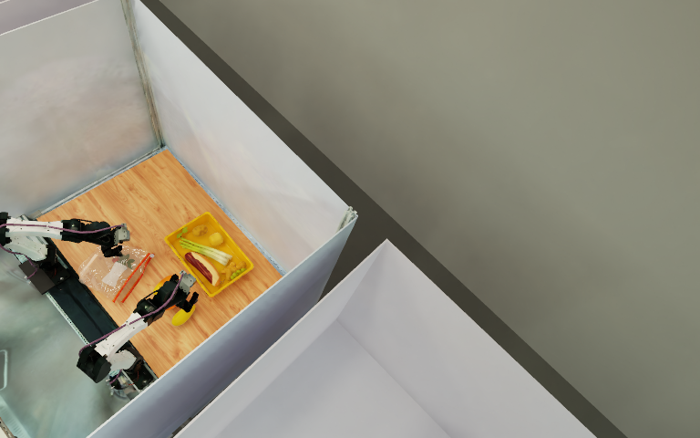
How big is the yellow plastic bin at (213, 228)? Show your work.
Actual size ≈ 37.2 cm
Edges: (185, 223), (232, 282)
Apparent size = √((232 - 185)² + (282 - 223)²) = 75 px
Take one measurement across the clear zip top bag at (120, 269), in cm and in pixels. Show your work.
Actual size ≈ 24.9 cm
Edges: (91, 252), (139, 281)
Apparent size = √((139 - 91)² + (281 - 252)²) = 56 px
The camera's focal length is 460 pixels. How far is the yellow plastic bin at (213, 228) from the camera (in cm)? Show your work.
Depth = focal length · actual size / apparent size = 460 · 37.2 / 75 = 228.2 cm
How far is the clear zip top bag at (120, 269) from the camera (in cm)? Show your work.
Depth = focal length · actual size / apparent size = 460 · 24.9 / 56 = 204.5 cm
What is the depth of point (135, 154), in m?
2.454
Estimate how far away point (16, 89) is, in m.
1.703
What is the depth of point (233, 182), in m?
2.130
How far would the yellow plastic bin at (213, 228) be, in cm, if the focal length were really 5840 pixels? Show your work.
Depth = focal length · actual size / apparent size = 5840 · 37.2 / 75 = 2896.6 cm
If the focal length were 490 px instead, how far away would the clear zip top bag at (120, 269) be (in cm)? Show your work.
Depth = focal length · actual size / apparent size = 490 · 24.9 / 56 = 217.9 cm
